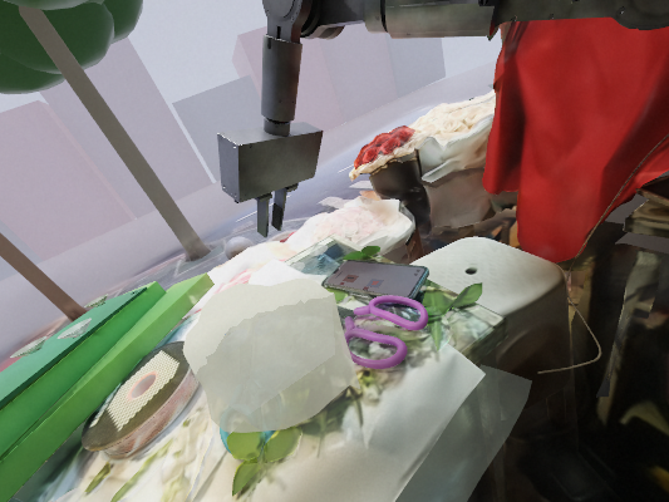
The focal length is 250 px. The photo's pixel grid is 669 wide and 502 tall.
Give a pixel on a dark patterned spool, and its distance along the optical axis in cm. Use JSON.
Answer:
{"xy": [109, 428], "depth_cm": 28.5}

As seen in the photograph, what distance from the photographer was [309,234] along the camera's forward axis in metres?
1.015

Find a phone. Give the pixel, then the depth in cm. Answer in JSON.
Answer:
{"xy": [375, 276], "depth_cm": 39.1}

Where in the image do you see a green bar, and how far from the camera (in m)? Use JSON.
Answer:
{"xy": [1, 476], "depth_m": 0.234}

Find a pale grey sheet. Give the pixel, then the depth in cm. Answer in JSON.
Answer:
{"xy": [284, 323], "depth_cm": 28.9}

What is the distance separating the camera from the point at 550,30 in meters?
0.467

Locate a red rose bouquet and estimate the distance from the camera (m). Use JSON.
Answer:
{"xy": [390, 170], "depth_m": 0.880}

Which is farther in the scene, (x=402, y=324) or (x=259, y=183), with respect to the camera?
(x=259, y=183)

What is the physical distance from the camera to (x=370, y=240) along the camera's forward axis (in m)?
0.789

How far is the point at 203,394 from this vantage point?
1.041 ft

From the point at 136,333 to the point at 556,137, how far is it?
0.862 m

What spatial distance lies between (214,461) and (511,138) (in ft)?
2.678

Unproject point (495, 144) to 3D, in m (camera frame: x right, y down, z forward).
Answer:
(0.390, -0.262, 0.647)

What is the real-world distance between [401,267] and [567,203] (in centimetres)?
42.9

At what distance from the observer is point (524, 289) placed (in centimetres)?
54.0

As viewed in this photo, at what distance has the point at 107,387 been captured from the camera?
33.6cm

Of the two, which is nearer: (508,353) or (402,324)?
(402,324)

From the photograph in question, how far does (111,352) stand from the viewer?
0.373 meters

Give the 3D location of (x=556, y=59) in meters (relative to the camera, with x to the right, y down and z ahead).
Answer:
(0.396, -0.345, 0.480)

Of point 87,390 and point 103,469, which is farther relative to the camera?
point 87,390

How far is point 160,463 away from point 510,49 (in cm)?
86.9

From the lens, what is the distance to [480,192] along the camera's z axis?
1074mm
